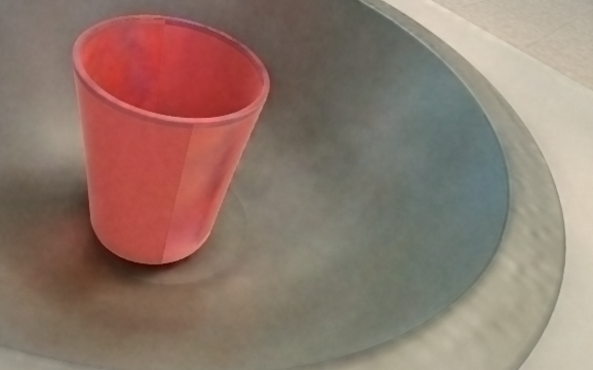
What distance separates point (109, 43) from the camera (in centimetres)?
10.6

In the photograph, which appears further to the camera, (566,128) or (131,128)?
(566,128)

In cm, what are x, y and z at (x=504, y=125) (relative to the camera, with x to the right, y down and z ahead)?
(5.0, -1.5, 11.3)

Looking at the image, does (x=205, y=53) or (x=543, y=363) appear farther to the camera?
(x=205, y=53)

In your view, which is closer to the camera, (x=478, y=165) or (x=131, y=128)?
(x=131, y=128)

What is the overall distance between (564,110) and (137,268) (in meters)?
0.13

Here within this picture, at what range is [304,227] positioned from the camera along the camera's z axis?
0.469ft

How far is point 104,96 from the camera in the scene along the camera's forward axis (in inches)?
3.34

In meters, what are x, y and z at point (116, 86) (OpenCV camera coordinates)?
(-0.046, -0.025, 0.116)

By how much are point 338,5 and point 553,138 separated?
7.7 centimetres

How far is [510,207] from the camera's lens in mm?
90

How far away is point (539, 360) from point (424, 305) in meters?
0.02

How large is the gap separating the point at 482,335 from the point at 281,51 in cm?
12.3

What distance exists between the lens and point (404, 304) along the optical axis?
92mm

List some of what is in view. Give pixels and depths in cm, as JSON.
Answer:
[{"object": "red cup", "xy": [160, 120], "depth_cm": 8.5}]

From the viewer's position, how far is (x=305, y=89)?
0.16m

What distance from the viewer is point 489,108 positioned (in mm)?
118

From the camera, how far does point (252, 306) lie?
11.9cm
